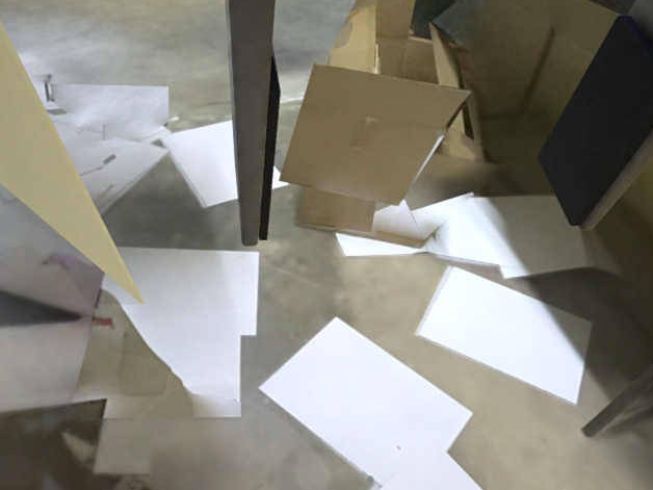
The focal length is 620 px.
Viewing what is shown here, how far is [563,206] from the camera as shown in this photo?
182 mm

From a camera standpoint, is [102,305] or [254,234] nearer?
[254,234]

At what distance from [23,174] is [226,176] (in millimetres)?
1115

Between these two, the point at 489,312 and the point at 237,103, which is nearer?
the point at 237,103

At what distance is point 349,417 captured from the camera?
1221 millimetres

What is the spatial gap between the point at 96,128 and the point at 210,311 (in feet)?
2.585

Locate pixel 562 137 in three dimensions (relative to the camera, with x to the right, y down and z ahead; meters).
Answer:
(0.069, -0.031, 0.181)

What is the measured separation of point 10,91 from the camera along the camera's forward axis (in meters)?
0.439

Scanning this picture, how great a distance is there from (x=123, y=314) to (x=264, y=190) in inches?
50.30

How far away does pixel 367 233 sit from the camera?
1.607 metres

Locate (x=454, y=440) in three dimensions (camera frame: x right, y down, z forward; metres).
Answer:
(0.249, 0.380, 1.211)

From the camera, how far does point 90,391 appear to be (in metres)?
1.201

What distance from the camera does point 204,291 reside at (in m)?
1.409

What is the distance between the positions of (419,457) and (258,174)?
113.5cm

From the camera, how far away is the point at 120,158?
1.718 meters

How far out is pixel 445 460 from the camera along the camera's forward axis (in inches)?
46.39

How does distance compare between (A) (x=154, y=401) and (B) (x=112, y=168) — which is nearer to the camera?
(A) (x=154, y=401)

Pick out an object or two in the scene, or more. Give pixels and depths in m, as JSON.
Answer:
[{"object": "blank white paper sheet", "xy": [356, 391], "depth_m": 1.265}]
